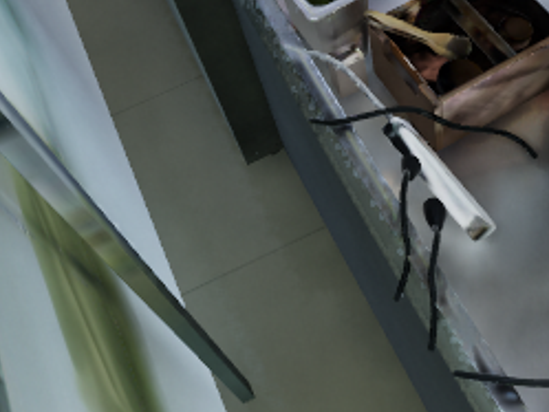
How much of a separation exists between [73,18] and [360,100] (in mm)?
1574

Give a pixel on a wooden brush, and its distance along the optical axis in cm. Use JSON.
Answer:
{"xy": [446, 45], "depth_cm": 92.9}

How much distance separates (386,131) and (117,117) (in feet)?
4.518

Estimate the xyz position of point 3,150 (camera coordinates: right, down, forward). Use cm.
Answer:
(-26.8, -5.5, 77.0)

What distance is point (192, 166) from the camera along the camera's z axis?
78.70 inches

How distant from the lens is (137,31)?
226.6 cm

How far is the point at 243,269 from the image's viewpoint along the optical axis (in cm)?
182.8

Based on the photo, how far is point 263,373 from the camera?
1699mm

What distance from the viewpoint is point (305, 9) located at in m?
0.905

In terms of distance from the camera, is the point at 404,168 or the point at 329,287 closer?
the point at 404,168

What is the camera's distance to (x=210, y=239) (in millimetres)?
1886

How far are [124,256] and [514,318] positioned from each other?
1.649ft

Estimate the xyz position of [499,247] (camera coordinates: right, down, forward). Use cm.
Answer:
(26.5, 4.9, 87.6)

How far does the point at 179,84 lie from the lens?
213.8 centimetres

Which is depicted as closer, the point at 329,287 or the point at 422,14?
the point at 422,14

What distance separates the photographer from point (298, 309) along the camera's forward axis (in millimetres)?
1752

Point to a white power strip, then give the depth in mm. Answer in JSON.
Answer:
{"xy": [448, 183], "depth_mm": 847}

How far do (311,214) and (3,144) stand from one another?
1.158 meters

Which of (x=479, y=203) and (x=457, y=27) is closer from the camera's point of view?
(x=479, y=203)
